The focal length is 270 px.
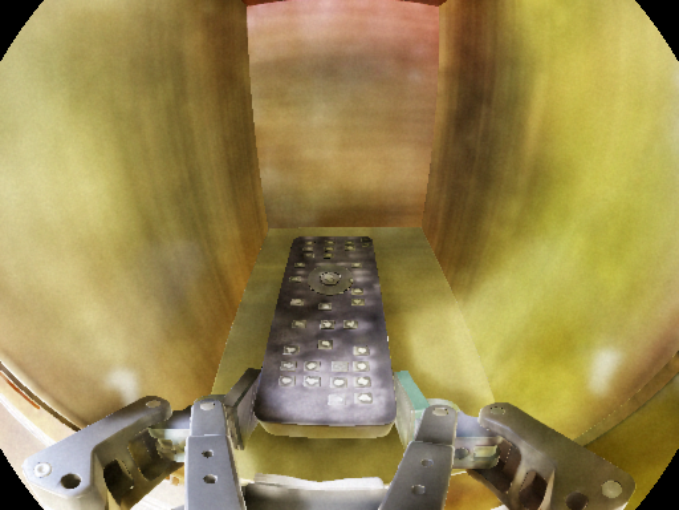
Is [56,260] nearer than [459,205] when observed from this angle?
Yes

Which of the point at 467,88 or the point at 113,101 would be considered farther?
the point at 467,88

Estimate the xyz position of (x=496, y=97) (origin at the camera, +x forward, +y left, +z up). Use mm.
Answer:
(113, -87, 87)

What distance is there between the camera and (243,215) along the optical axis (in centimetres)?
20.1

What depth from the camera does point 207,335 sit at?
135mm

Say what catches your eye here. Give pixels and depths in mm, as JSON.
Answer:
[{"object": "remote control", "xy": [322, 368], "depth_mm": 109}]

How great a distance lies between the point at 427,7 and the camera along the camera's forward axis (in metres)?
0.15

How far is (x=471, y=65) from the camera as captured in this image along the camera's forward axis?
13.1cm

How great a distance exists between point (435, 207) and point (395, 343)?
13.2 centimetres

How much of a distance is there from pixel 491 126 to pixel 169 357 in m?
0.20

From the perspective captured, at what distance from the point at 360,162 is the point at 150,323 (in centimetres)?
21.3

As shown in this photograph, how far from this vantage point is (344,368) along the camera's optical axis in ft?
0.36

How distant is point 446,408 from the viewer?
73mm

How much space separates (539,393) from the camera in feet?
0.28

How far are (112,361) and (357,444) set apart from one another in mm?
111

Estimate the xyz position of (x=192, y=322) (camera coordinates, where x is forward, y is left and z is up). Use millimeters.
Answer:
(121, 75, -34)

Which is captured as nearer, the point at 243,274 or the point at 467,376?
the point at 467,376

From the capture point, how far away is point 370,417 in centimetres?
9.0
